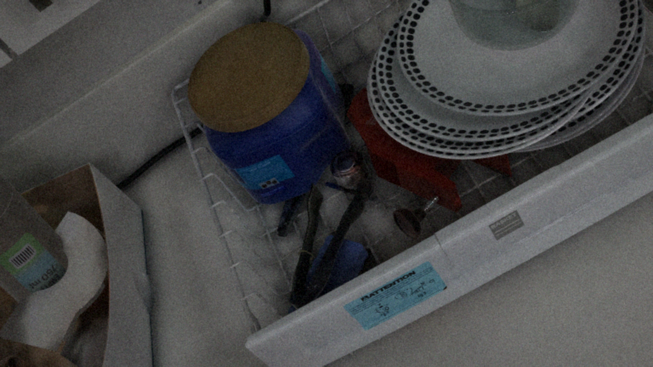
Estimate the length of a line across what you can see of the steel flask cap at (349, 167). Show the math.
Physical span ≈ 4.0 cm
Endpoints: (335, 178), (363, 159)
Span in pixels = √((363 − 335)² + (178 − 159)²) = 34 px
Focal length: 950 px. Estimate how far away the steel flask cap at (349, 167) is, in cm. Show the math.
Distance from the camera = focal length × physical span ÷ span in pixels = 950 × 4.0 ÷ 34 = 111.8 cm
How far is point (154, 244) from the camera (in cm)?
122.8
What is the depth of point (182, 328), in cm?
114.0
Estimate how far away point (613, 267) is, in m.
0.966
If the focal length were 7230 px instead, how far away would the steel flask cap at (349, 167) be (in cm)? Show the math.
Distance from the camera = focal length × physical span ÷ span in pixels = 7230 × 4.0 ÷ 34 = 850.6 cm
